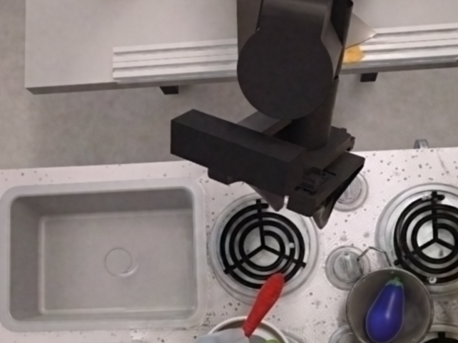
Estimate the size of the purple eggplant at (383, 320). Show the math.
Actual size ≈ 7.3 cm
Opposite edges: (374, 341), (402, 284)
Size in the image = √((402 - 374)² + (341 - 284)²) = 64 px
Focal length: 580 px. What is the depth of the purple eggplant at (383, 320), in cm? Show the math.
Distance = focal length × actual size / size in the image = 580 × 7.3 / 64 = 66.2 cm
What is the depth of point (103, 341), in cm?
72.0
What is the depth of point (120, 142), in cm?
138.3
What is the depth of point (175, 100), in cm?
138.1
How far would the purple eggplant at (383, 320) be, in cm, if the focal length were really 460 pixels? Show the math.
Distance = focal length × actual size / size in the image = 460 × 7.3 / 64 = 52.5 cm
